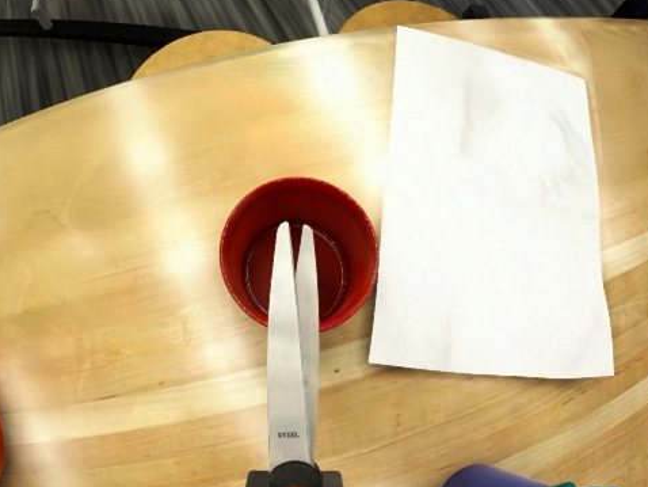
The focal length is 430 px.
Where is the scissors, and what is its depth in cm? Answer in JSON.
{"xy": [300, 297], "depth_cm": 15.0}
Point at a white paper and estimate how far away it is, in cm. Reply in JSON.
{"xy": [490, 232], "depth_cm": 31.4}
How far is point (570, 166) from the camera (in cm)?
33.3
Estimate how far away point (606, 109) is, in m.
0.354
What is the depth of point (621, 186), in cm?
33.3
